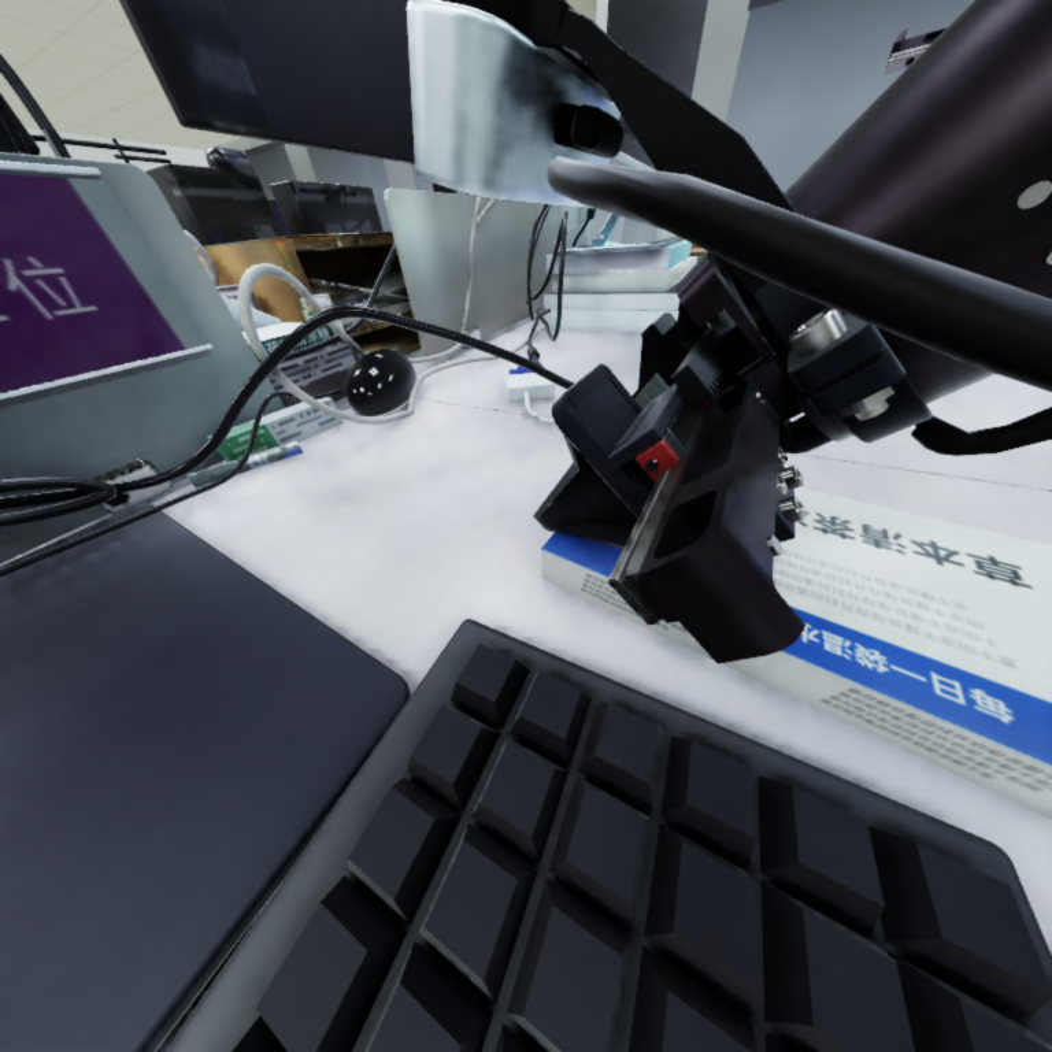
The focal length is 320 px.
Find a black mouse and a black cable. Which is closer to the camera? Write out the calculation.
Black mouse: at (385, 388), depth ≈ 29.6 cm
Black cable: at (485, 347), depth ≈ 22.0 cm
Comparison: 22.0 < 29.6
Closer: black cable
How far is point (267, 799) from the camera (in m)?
0.090
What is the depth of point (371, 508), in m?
0.200
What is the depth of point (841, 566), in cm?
12.0
